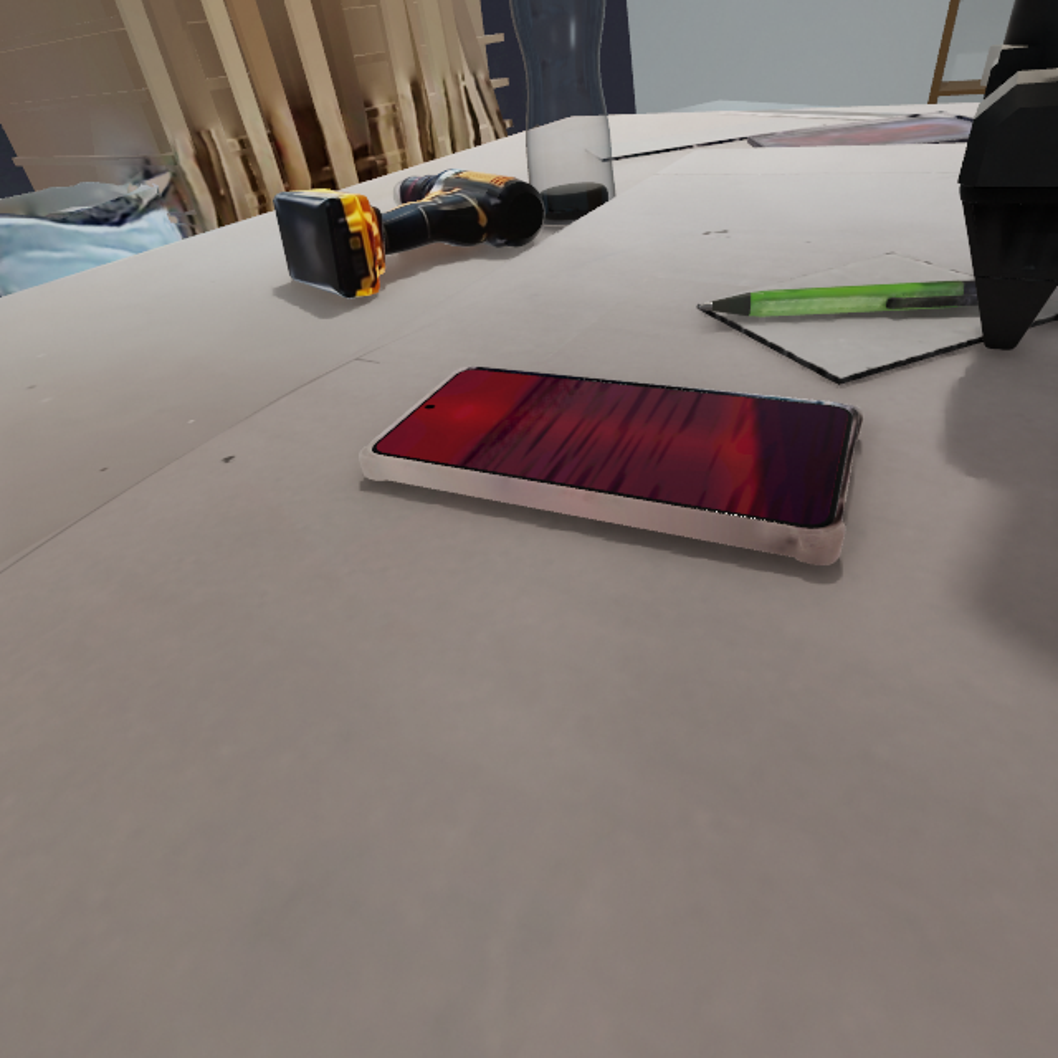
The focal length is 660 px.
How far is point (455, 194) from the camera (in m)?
0.579
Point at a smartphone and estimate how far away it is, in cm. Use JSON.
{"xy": [786, 485], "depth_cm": 20.5}
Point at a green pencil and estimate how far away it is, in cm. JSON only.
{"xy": [933, 298], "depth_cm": 30.6}
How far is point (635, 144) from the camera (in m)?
0.920
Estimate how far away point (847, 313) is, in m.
0.323
